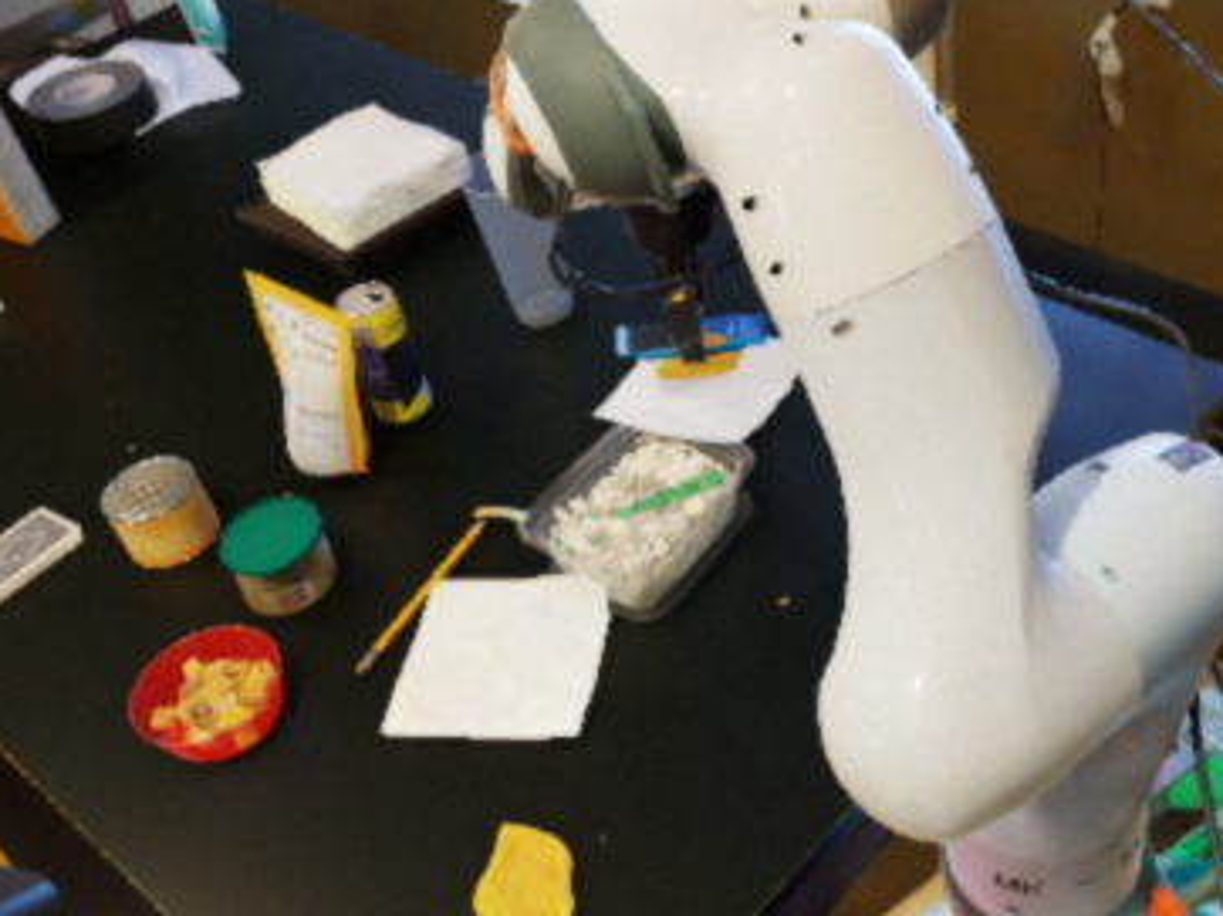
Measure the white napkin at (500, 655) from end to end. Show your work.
Actual span ≈ 16.6 cm
Edge pixels: (408, 655), (601, 655)
Apparent span = 601 - 408 = 193 px
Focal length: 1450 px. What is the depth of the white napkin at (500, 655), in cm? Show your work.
Depth = focal length · actual span / apparent span = 1450 · 16.6 / 193 = 124.7 cm
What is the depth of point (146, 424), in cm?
148.3
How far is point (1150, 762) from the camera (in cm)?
72.5
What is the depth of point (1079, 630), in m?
0.64
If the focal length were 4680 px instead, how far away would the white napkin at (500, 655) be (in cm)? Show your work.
Depth = focal length · actual span / apparent span = 4680 · 16.6 / 193 = 402.5 cm
